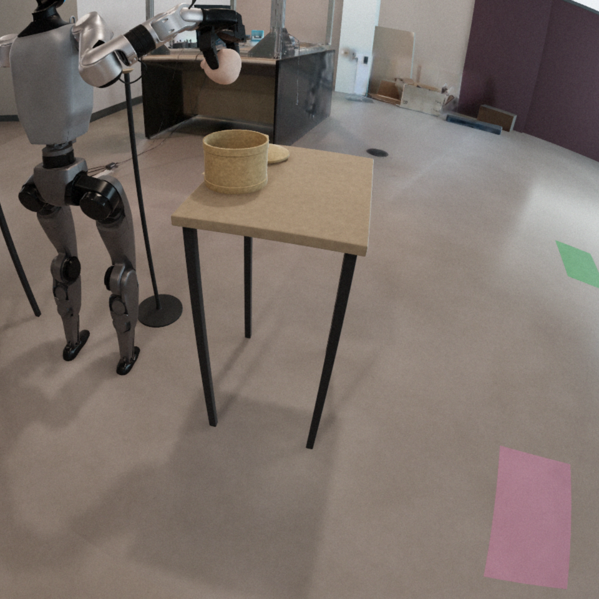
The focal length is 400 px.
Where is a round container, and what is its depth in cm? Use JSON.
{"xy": [229, 156], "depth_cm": 69.9}
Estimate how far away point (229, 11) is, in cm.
64.9
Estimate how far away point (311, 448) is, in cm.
111.5
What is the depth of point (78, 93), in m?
0.755
